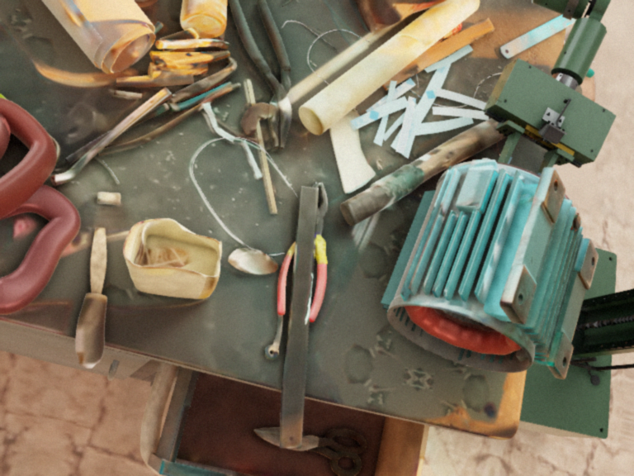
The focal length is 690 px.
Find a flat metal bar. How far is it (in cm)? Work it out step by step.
Location: (301, 272)
Opposite edges: (289, 447), (307, 186)
Size in the image = sqrt((307 - 289)^2 + (447 - 186)^2) = 262 px
True size ≈ 32.6 cm
Depth = focal length * true size / size in the image = 690 * 32.6 / 262 = 85.9 cm
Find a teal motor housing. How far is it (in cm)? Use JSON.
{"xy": [476, 273], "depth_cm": 76.6}
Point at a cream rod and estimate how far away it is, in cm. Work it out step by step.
Location: (391, 54)
Opposite edges: (379, 47), (398, 71)
Size in the image = sqrt((398 - 379)^2 + (71 - 47)^2) = 31 px
True size ≈ 4.3 cm
Depth = focal length * true size / size in the image = 690 * 4.3 / 31 = 95.7 cm
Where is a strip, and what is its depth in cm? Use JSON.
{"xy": [464, 51], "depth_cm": 105.3}
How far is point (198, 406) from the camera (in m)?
1.031
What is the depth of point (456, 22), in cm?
100.7
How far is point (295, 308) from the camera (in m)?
0.866
